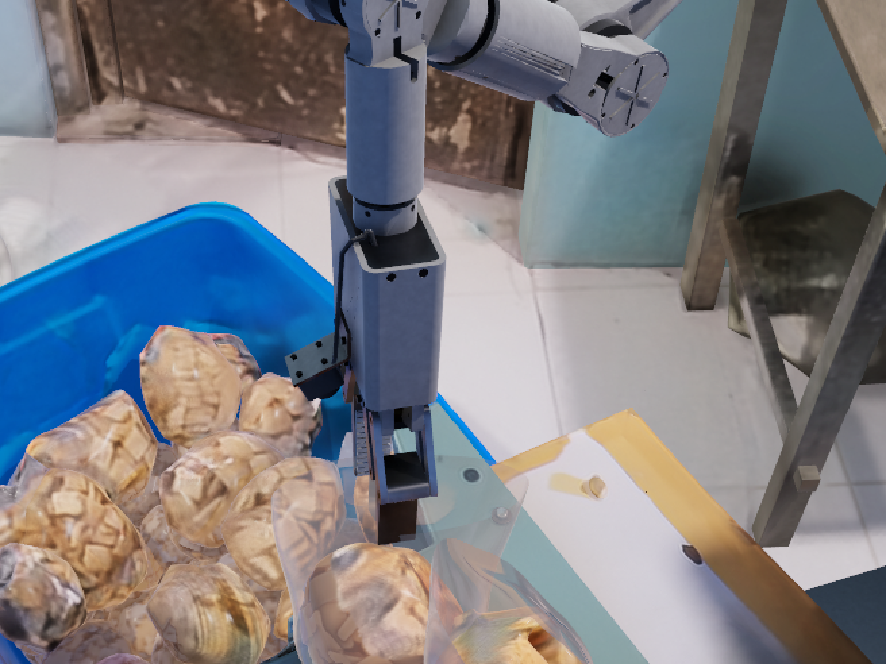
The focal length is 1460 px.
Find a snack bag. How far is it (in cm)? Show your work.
Position in the image: (231, 636)
Endpoints: (155, 589), (264, 644)
Size in pixels = √((264 - 155)² + (644 - 589)²) = 122 px
Real size ≈ 13.2 cm
Depth = focal length · real size / size in pixels = 1460 · 13.2 / 122 = 158.0 cm
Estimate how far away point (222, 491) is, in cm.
167.6
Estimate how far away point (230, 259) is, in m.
1.841
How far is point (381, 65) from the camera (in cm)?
69.9
